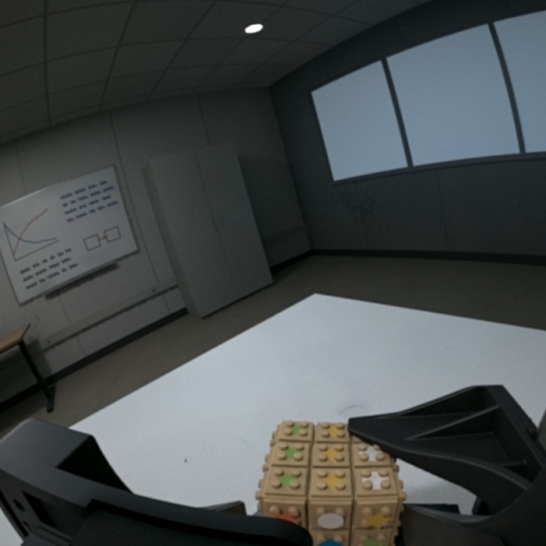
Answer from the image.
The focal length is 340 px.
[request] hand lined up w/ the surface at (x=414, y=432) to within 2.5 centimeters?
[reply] No.
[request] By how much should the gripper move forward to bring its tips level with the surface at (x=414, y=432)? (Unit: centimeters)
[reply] 3 centimeters forward.
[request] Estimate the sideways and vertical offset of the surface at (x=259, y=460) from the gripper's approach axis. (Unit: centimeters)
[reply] To line the gripper up with the surface at (x=259, y=460) in its own frame, it should move 10 centimeters left and 21 centimeters down.
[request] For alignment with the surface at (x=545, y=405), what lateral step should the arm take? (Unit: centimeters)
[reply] From here, 31 centimeters right.
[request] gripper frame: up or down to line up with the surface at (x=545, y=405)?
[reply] To aim directly at the surface at (x=545, y=405), the end effector must shift, in its own frame, down.
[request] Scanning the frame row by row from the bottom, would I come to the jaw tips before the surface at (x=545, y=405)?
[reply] Yes.
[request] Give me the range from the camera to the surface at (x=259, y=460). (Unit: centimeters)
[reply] 45 centimeters from the camera.
